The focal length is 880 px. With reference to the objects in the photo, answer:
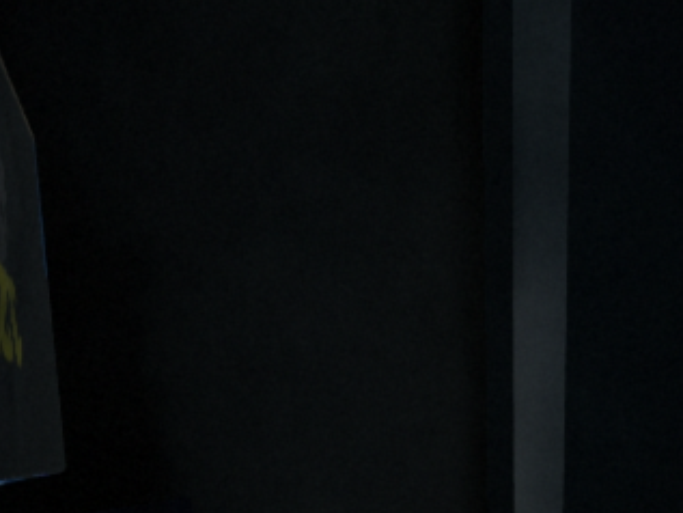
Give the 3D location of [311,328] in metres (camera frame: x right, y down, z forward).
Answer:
(-0.012, 0.027, 0.345)

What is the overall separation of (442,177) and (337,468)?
0.416ft

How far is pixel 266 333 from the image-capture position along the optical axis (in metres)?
0.341

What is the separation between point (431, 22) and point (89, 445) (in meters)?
0.204

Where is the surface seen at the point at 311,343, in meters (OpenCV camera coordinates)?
(-0.012, 0.033, 0.347)

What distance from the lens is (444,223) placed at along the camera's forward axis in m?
0.344

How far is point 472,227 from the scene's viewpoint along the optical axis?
348mm

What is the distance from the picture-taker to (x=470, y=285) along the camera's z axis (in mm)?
356

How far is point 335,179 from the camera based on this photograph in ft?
1.071

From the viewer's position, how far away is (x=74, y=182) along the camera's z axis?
0.301 metres

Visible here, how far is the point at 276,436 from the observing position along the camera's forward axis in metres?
0.358

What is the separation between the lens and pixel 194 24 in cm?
29.3

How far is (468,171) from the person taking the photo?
0.339 metres

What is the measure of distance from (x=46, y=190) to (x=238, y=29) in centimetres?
8.8

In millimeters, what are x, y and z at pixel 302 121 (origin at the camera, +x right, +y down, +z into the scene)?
(-14, -48, 315)
